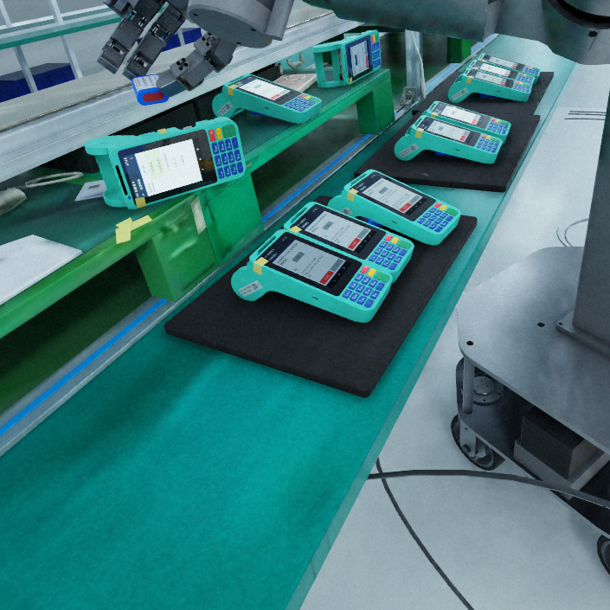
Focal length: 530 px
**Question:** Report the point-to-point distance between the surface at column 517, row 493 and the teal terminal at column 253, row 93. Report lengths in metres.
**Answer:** 0.983 meters

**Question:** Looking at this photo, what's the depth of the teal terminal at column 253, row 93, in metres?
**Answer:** 0.824 meters

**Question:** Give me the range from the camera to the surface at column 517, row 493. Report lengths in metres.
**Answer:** 1.156 meters

